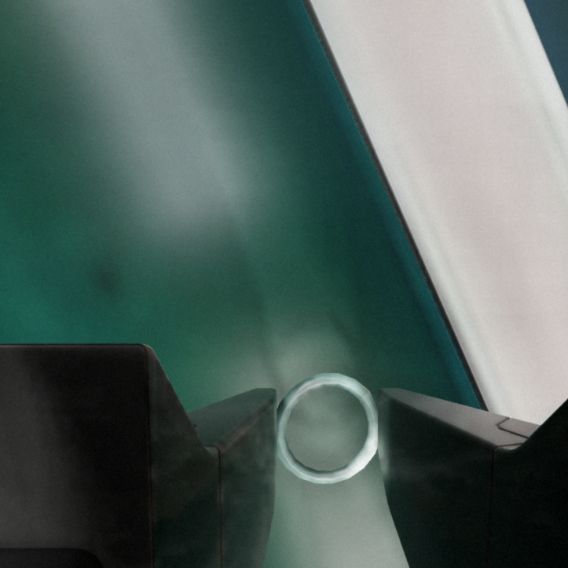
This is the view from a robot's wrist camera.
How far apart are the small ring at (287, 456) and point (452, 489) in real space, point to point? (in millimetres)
44 millimetres
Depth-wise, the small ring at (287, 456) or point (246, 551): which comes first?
point (246, 551)
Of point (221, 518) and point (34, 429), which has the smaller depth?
point (34, 429)
